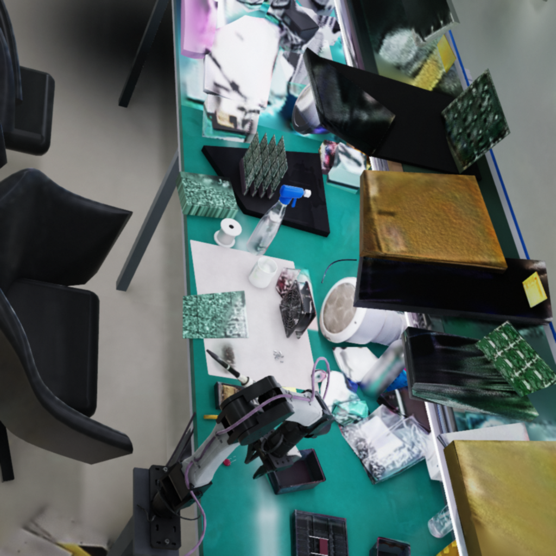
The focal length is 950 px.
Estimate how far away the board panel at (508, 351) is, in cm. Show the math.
Physical span ≈ 15.5 cm
Endpoints: (491, 331), (541, 389)
Apparent span = sqrt((541 - 491)^2 + (389 - 331)^2) = 77 px
Distance = focal length * physical span / apparent span = 950 * 15.5 / 77 = 191.2 cm
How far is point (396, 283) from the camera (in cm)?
209.8
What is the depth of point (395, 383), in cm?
267.7
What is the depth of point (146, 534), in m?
2.125
